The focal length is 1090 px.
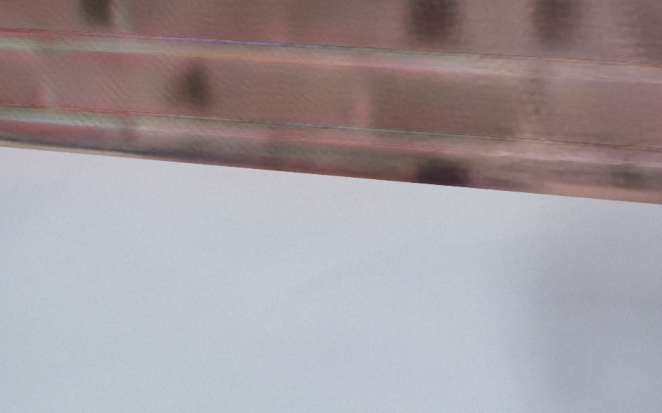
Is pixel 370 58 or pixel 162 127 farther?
pixel 162 127

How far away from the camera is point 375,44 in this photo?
30.92 inches

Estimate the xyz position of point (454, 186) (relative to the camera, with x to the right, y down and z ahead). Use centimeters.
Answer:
(9.1, -1.5, 80.9)

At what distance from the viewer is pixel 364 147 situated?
32.04 inches

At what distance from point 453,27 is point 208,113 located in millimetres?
198

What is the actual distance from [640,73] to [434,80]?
0.143 metres

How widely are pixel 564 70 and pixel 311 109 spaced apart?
18.5 centimetres

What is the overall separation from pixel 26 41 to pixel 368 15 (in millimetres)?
272

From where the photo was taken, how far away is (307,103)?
812 mm

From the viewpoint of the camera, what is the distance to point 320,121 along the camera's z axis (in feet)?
2.672

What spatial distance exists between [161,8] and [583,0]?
305mm

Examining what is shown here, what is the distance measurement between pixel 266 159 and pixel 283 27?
0.339 ft

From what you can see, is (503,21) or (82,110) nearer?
(503,21)

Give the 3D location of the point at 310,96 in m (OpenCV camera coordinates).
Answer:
(-0.015, -0.081, 0.810)

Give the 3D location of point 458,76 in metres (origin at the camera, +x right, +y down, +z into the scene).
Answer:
(0.091, -0.093, 0.780)

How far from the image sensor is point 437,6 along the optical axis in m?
0.767

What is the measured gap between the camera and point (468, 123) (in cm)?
79.0

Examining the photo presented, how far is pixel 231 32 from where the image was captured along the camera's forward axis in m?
0.806

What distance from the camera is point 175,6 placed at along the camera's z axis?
809 mm

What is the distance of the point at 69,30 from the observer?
834 mm
